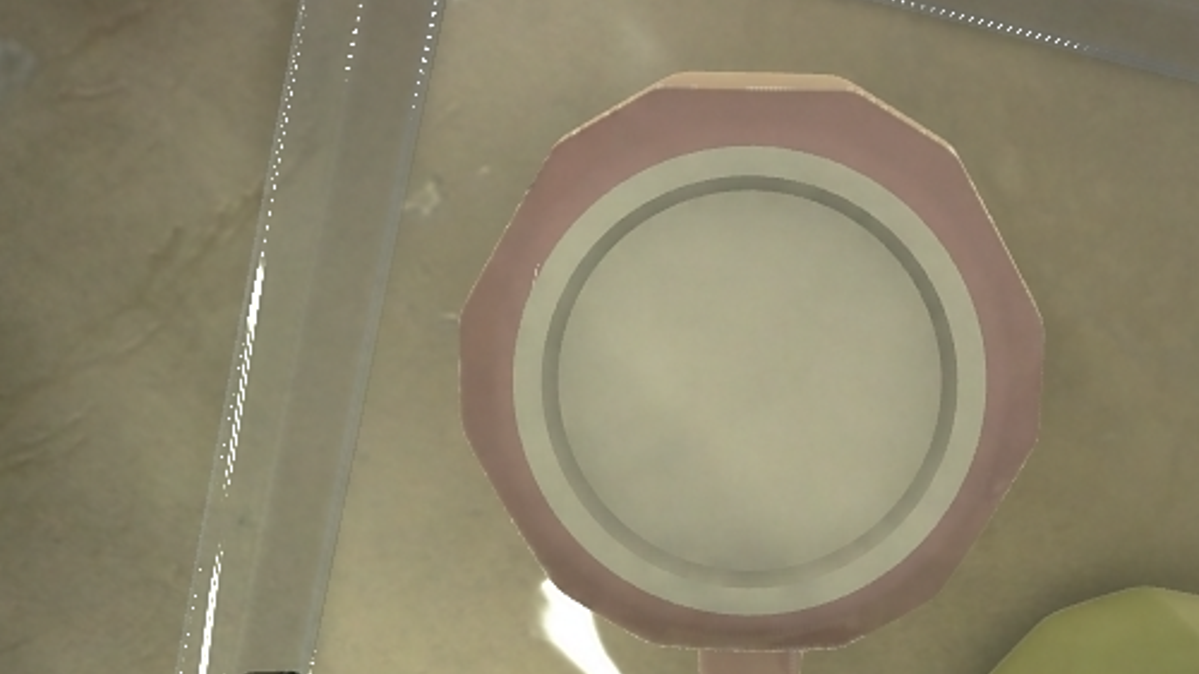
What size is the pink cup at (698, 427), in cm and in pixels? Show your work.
Physical size ≈ 6.9 cm
Opposite edges: (565, 594), (935, 134)
Size in the image = sqrt((935 - 565)^2 + (594 - 134)^2) = 590 px
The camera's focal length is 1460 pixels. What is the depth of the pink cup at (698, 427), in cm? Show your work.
Distance = focal length * physical size / size in the image = 1460 * 6.9 / 590 = 17.1 cm
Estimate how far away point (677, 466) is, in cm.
16.9
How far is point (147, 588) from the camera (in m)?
0.293
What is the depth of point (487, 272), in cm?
16.9
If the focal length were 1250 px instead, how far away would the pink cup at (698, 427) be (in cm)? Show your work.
Distance = focal length * physical size / size in the image = 1250 * 6.9 / 590 = 14.6 cm
